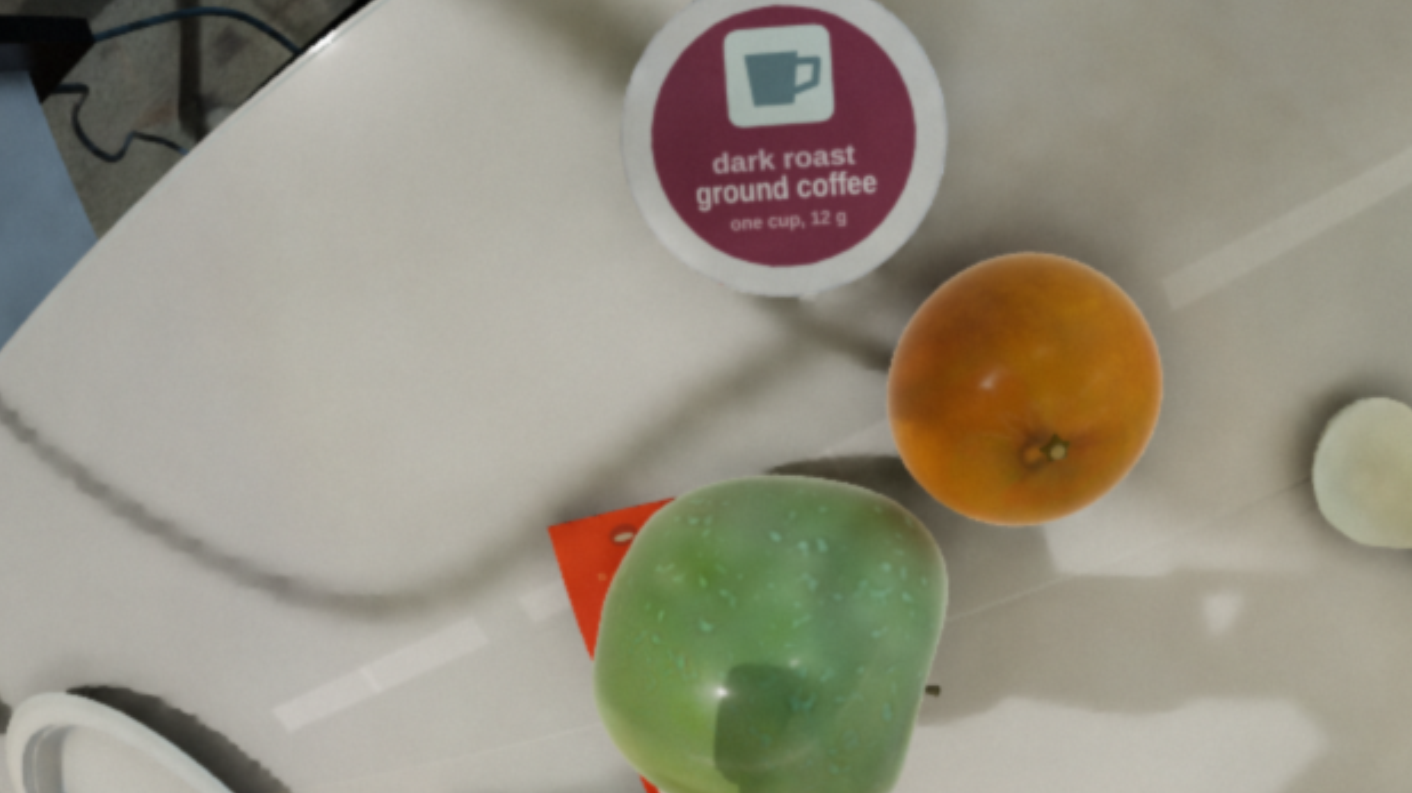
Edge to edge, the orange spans 5.0 cm.
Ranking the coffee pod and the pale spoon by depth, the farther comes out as the pale spoon.
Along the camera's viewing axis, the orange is 14.7 cm out.
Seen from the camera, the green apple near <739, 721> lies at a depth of 13.9 cm.
